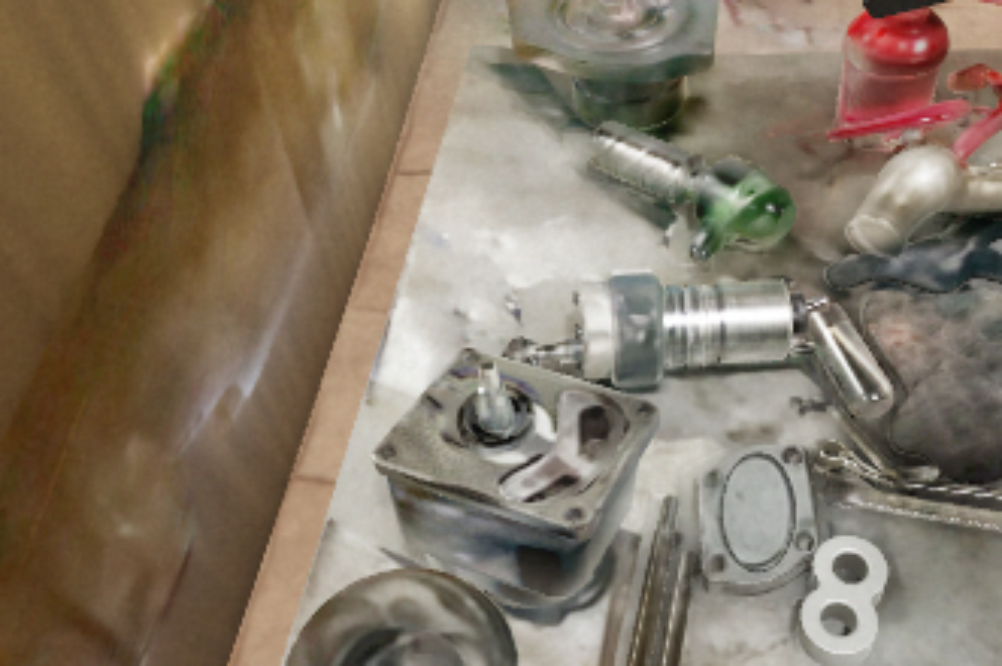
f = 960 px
Prompt: Quick check: width of the grey cover plate at (737,546)?
Response: Around 6.9 centimetres

Prompt: Tell me how far into the scene the grey cover plate at (737,546) sits, measured from the camera.
Response: Around 56.6 centimetres

